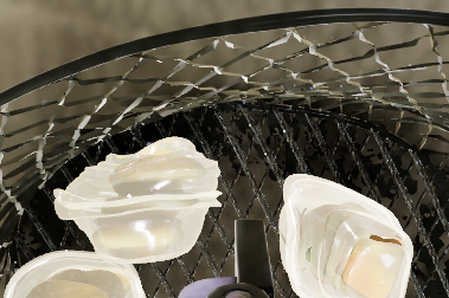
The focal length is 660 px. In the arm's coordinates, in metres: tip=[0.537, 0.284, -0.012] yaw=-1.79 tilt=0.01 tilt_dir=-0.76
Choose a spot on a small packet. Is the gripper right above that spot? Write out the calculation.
Small packet: pixel (361, 264)
Where the gripper would land: (344, 224)
Offset right in the picture ≈ 0.005 m
Offset up in the picture ≈ -0.011 m
Picture right, in the arm's axes = (cos(yaw), sin(yaw)) = (cos(-1.79), sin(-1.79)) = (-0.217, -0.976)
Picture up, in the arm's axes = (-sin(yaw), cos(yaw)) = (0.976, -0.217)
Move = offset right × picture right + offset up × picture up = 0.005 × (-0.217, -0.976) + (-0.011) × (0.976, -0.217) = (-0.012, -0.002) m
Goal = tip + move = (0.537, 0.284) + (-0.012, -0.002) = (0.525, 0.282) m
Distance to move = √((-0.012)² + (-0.002)²) = 0.012 m
Lined up (within 0.02 m)? 0.012 < 0.02, so yes
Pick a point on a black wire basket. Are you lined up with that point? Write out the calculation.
Black wire basket: pixel (139, 121)
Where the gripper would land: (344, 224)
Offset right in the picture ≈ -0.055 m
Offset up in the picture ≈ 0.033 m
Picture right, in the arm's axes = (cos(yaw), sin(yaw)) = (cos(-1.79), sin(-1.79)) = (-0.217, -0.976)
Picture up, in the arm's axes = (-sin(yaw), cos(yaw)) = (0.976, -0.217)
Move = offset right × picture right + offset up × picture up = -0.055 × (-0.217, -0.976) + 0.033 × (0.976, -0.217) = (0.044, 0.047) m
Goal = tip + move = (0.537, 0.284) + (0.044, 0.047) = (0.581, 0.331) m
Distance to move = √(0.044² + 0.047²) = 0.064 m
Lined up (within 0.02 m)? 0.064 ≥ 0.02, so no
